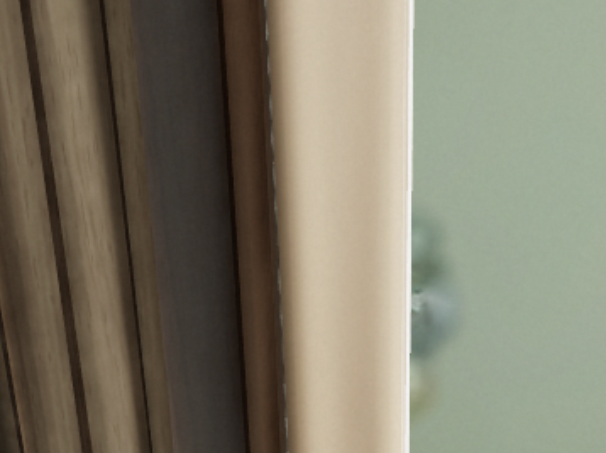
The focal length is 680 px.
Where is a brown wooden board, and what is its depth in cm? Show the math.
Position in the image: (359, 110)
Endpoints: (274, 199), (410, 199)
Size in the image = 410 - 274 = 136 px
Real size ~ 1.5 cm
Distance = focal length * real size / size in the image = 680 * 1.5 / 136 = 7.5 cm
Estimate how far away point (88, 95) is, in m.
0.134
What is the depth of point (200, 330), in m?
0.119
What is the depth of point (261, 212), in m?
0.135
